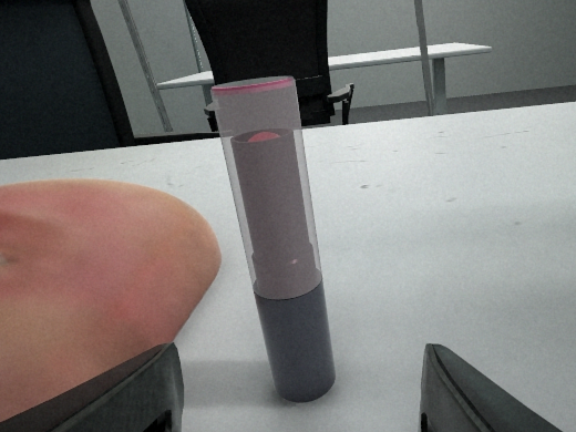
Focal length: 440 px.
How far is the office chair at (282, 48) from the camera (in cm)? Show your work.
Physical span: about 42.0 cm
Edge pixels: (210, 67), (326, 38)
Span in pixels = sqrt((326 - 210)^2 + (67 - 38)^2) = 120 px
Distance from the camera = focal length * physical span / span in pixels = 440 * 42.0 / 120 = 154.0 cm
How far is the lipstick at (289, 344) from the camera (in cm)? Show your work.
Physical span: about 1.8 cm
Edge pixels: (265, 349), (331, 337)
Span in pixels = sqrt((331 - 265)^2 + (349 - 337)^2) = 67 px
Distance from the camera = focal length * physical span / span in pixels = 440 * 1.8 / 67 = 11.8 cm
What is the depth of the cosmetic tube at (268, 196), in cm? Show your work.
Physical span: about 5.3 cm
Edge pixels: (251, 78), (283, 298)
Span in pixels = sqrt((283 - 251)^2 + (298 - 78)^2) = 222 px
Distance from the camera = focal length * physical span / span in pixels = 440 * 5.3 / 222 = 10.5 cm
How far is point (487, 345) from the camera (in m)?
0.139
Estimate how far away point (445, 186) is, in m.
0.276
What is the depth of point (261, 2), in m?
1.400
